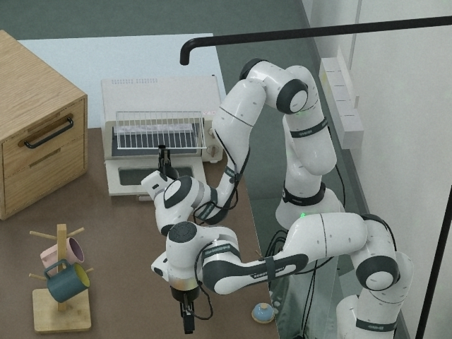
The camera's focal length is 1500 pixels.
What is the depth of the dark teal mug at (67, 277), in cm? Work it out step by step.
True span ≈ 11.7 cm
Opposite edges: (48, 289), (83, 269)
Span in the image = √((83 - 48)² + (289 - 269)²) = 40 px
Distance = focal length · true span / span in the image = 1500 · 11.7 / 40 = 438.8 cm
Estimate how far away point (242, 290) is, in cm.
439.3
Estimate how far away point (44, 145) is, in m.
4.474
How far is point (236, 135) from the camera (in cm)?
418.4
